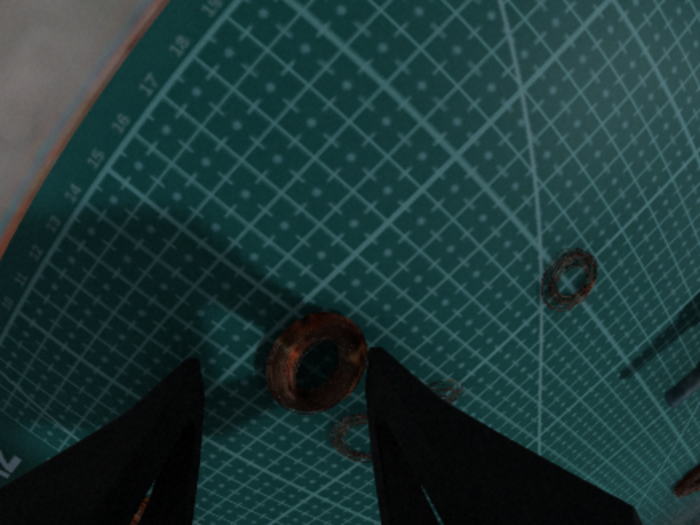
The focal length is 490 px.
Prompt: Quick check: how far is the little copper coil located at (590, 276) from the small copper coil located at (319, 328)? Give it in cm.
Response: 7.2

Prompt: Report the depth value at point (444, 244). Give it in cm.
Response: 11.0

Prompt: Guess how far the small copper coil located at (319, 328) is from the lens. Give it in cm.
Response: 11.1

